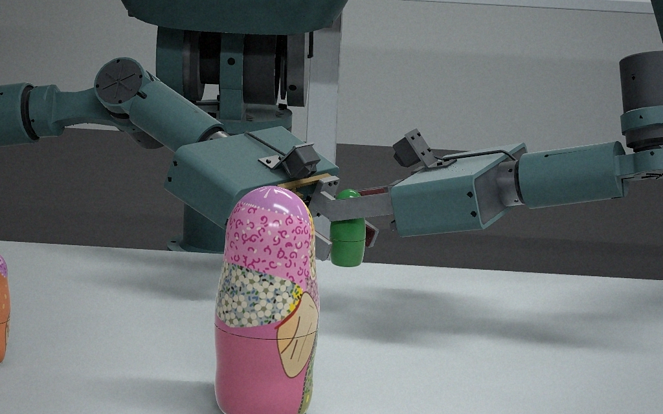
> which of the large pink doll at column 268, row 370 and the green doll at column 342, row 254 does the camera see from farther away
green doll
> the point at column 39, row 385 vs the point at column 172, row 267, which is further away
point at column 172, row 267
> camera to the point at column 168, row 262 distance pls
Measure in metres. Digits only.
1.97
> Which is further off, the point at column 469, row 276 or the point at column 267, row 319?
point at column 469, row 276
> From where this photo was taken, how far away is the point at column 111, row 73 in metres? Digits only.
1.96
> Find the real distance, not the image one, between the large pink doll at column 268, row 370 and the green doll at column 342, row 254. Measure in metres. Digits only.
0.29
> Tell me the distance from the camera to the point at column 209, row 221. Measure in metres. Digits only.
2.21
